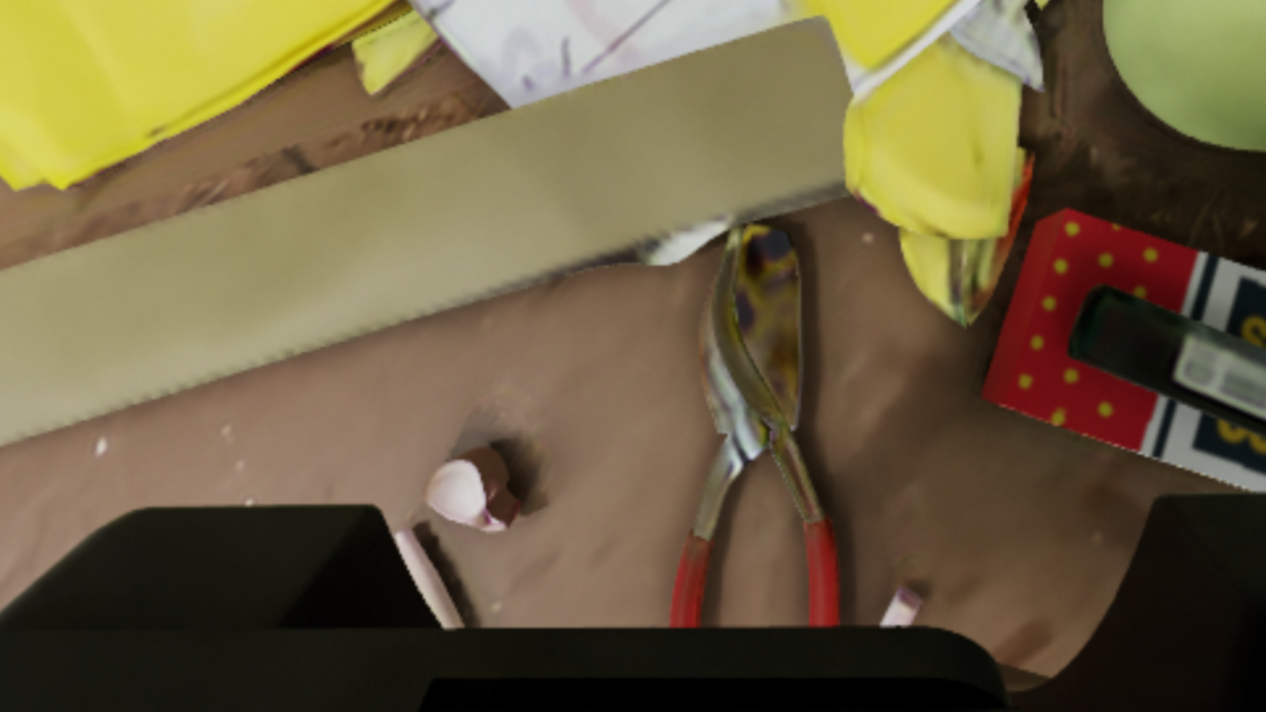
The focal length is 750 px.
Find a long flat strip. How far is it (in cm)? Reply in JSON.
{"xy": [140, 327], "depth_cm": 22.5}
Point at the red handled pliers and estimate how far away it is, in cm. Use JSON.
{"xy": [768, 295], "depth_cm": 22.0}
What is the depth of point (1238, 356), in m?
0.189
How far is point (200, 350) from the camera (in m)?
0.224
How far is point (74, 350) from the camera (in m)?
0.226
